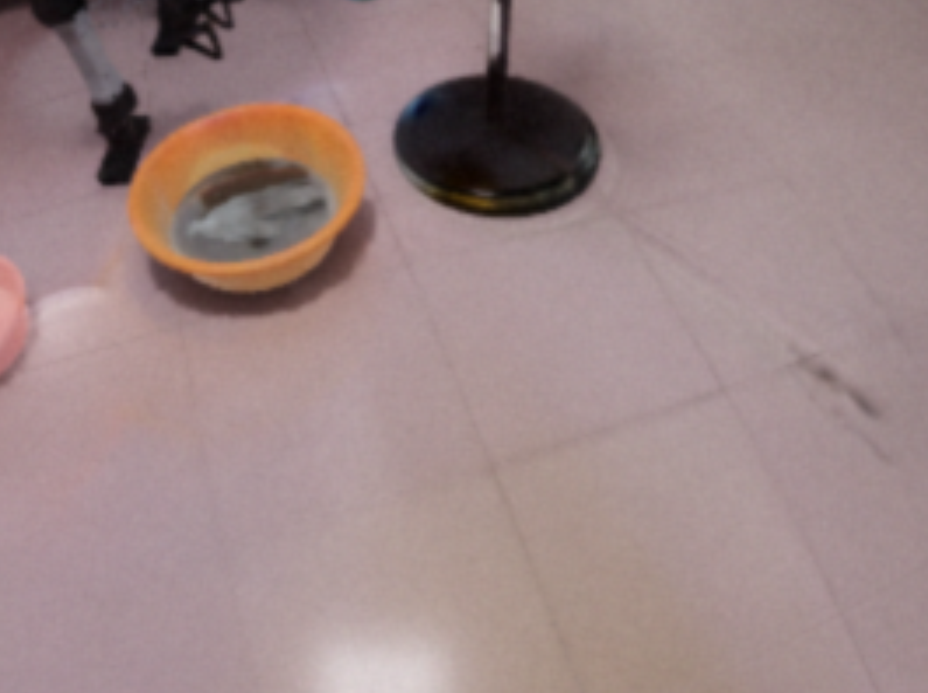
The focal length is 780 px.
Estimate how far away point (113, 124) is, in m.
1.417
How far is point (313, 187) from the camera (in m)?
1.405
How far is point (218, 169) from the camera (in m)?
1.444
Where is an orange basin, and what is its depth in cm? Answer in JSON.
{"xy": [208, 152], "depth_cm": 141.6}
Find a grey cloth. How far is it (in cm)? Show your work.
Position in the image: (257, 215)
Edge pixels: (185, 237), (325, 197)
Size in the image = √((325 − 185)² + (237 − 197)²) = 146 px
True size ≈ 26.0 cm
Depth = focal length × true size ÷ size in the image = 780 × 26.0 ÷ 146 = 138.9 cm
